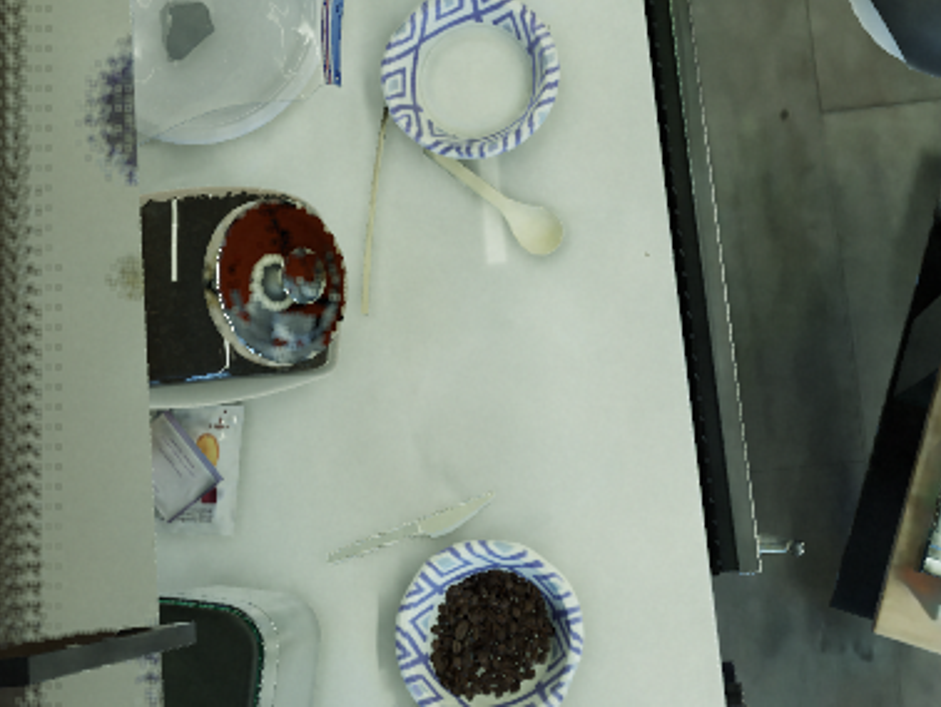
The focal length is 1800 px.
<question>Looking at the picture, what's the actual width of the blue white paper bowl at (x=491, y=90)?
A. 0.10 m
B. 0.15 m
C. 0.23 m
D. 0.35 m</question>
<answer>B</answer>
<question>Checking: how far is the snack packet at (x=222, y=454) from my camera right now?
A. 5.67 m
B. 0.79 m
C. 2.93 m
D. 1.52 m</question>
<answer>D</answer>
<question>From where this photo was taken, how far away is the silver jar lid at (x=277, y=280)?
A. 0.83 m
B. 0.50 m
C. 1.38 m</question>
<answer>C</answer>
